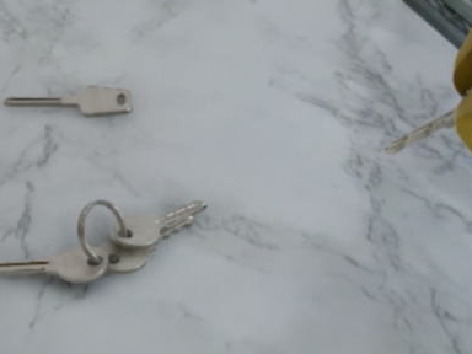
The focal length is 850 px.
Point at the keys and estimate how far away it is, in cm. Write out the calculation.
Position in the image: (130, 253)
Endpoints: (87, 205), (100, 276)
Size in the image = √((100 − 87)² + (276 − 205)²) = 72 px
True size ≈ 2.3 cm
Depth = focal length × true size / size in the image = 850 × 2.3 / 72 = 27.2 cm
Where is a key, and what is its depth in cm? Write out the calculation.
Position in the image: (90, 97)
Endpoints: (3, 102), (131, 102)
Size in the image = 131 − 3 = 128 px
True size ≈ 5.2 cm
Depth = focal length × true size / size in the image = 850 × 5.2 / 128 = 34.5 cm
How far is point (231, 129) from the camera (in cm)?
35.0
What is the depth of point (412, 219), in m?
0.307
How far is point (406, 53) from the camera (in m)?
0.423
